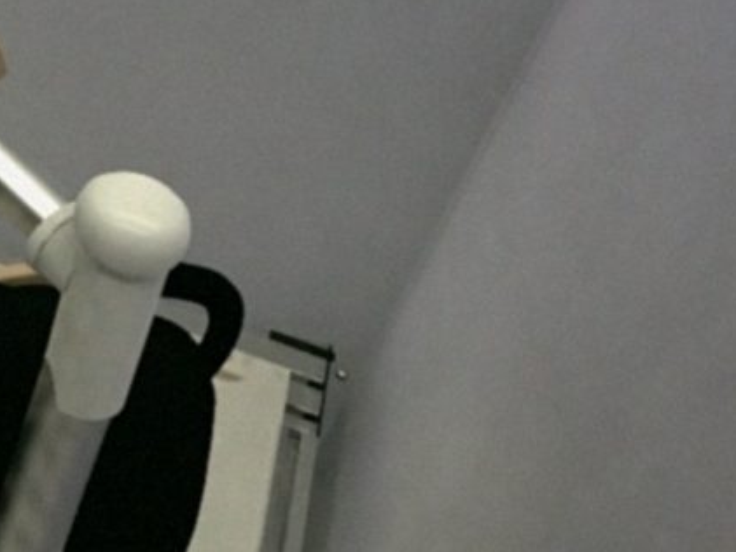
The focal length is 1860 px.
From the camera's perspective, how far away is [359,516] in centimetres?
104.6

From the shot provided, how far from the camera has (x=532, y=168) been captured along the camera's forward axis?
0.943 metres

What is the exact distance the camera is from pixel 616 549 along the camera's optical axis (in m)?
0.638

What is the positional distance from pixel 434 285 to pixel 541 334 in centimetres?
25.4

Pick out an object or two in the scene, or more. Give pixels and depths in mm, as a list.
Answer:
- clothes rack [67, 418]: 503 mm

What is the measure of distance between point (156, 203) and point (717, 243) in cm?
24.6

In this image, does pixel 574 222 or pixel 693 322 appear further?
pixel 574 222

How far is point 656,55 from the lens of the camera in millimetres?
800

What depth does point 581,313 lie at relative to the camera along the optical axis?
2.535ft

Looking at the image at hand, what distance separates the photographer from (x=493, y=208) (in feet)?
3.260

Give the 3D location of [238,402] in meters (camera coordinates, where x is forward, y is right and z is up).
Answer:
(1.089, -0.076, -0.074)

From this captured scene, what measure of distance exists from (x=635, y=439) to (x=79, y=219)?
26.0 cm

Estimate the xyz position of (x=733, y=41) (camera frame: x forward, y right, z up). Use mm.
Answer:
(708, 135, 88)

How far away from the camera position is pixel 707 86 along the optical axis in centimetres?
71.9

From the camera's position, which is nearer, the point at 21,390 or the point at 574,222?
the point at 21,390

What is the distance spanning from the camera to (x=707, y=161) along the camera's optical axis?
688mm
